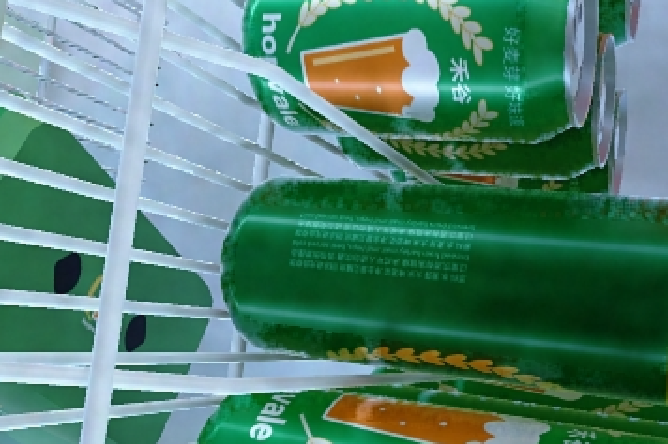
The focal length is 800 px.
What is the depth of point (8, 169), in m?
0.191
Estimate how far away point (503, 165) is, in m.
0.329
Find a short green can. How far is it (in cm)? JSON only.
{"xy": [518, 49], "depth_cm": 24.1}
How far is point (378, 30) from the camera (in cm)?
25.3
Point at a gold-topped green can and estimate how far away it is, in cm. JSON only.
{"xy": [637, 296], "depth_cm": 22.7}
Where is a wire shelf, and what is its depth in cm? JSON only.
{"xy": [259, 175], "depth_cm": 30.6}
